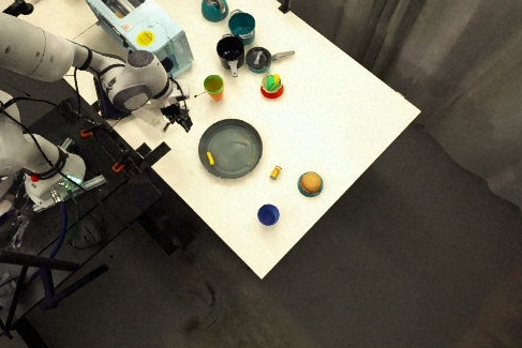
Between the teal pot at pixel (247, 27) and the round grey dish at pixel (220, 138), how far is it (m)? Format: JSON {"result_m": 0.5}
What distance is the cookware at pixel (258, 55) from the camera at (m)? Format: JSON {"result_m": 1.4}
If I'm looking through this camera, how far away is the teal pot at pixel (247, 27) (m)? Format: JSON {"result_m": 1.5}
